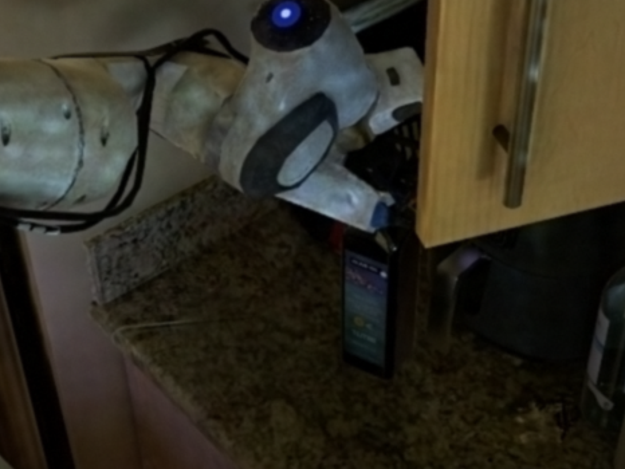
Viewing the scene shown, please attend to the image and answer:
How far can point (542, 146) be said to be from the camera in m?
0.751

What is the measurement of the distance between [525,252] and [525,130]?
66.8cm

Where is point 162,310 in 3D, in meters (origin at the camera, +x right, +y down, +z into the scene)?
(-0.199, 0.101, 1.559)

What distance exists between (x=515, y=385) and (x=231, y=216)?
467 millimetres

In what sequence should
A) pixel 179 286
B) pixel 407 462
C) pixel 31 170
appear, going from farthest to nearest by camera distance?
pixel 179 286 → pixel 407 462 → pixel 31 170

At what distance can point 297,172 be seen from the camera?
102.6cm

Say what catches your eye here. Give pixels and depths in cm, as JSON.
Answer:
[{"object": "air fryer", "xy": [474, 294], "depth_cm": 145.6}]

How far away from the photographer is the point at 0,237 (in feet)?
4.778

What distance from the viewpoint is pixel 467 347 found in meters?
1.501

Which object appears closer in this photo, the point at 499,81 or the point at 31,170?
the point at 499,81

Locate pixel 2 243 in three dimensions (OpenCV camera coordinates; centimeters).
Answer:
(-38.9, 1.1, 146.3)

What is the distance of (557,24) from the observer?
689 millimetres

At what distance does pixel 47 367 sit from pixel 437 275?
594 millimetres

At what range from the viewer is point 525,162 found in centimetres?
70.9

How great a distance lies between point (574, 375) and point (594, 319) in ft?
0.311

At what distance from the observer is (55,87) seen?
0.794 m

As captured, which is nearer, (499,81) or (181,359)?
(499,81)

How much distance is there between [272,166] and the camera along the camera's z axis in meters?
0.998
